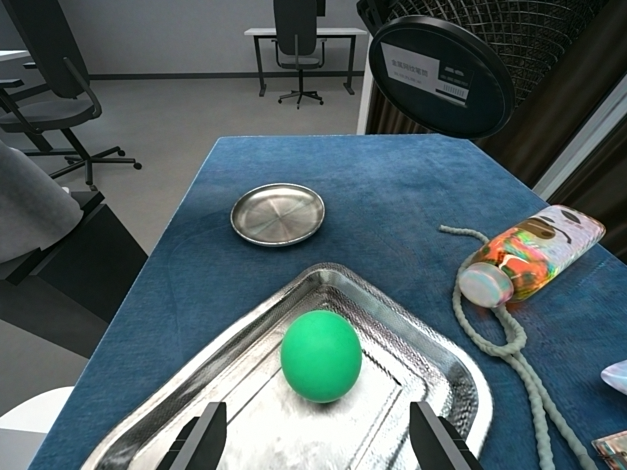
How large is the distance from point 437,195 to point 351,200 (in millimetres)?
147

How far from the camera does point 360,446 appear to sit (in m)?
0.164

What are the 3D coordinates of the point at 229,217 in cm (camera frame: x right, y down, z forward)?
(-12.7, -2.6, 34.3)

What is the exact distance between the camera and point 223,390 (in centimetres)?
18.7

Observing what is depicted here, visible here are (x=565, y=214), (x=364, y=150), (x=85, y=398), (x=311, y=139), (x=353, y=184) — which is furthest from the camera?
(x=311, y=139)

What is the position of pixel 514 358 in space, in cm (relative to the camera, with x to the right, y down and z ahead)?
(18.0, 11.0, 20.3)

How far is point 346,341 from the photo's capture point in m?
0.160

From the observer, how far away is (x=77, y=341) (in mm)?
411

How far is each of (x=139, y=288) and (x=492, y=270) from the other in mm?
367

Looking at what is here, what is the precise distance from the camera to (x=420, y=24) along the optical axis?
0.298 ft

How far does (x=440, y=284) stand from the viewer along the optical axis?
0.261 m

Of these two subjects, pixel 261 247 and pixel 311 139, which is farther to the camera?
pixel 311 139

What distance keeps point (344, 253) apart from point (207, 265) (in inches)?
6.73

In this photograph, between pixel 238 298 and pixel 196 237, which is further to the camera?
pixel 196 237

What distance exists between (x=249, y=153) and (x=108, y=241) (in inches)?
11.68

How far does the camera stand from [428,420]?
0.093 m

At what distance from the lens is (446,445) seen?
0.270 feet
